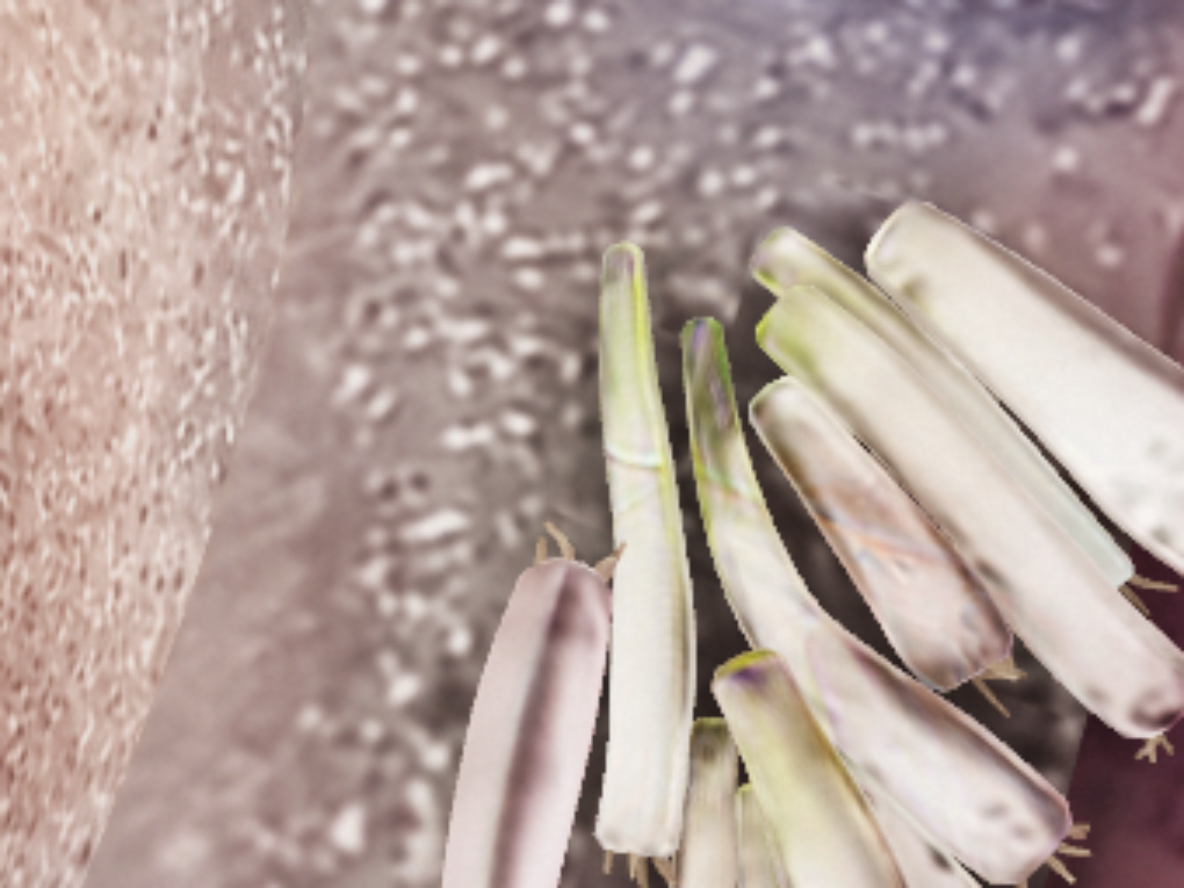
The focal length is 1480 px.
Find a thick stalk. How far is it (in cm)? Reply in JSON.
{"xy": [1178, 510], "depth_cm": 16.0}
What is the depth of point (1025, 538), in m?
0.16
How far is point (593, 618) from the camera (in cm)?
12.2
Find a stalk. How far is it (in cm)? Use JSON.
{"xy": [1063, 635], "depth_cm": 16.0}
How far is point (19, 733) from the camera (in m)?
0.31
